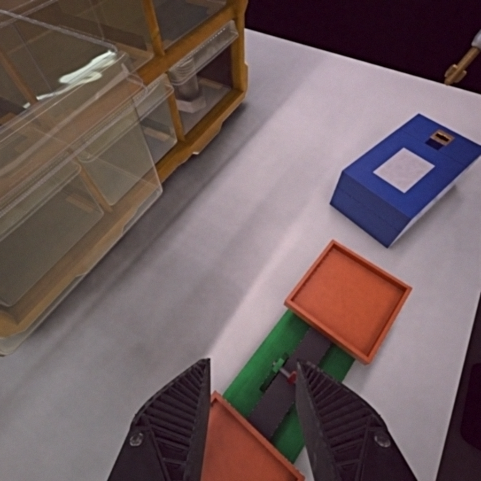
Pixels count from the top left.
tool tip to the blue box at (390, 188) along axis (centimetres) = 13.9
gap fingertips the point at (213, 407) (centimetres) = 6.3
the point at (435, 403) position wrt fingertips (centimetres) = right 14.3, down 7.0 and forward 6.1
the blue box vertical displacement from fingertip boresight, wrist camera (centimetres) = up 9.0
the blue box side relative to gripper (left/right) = right
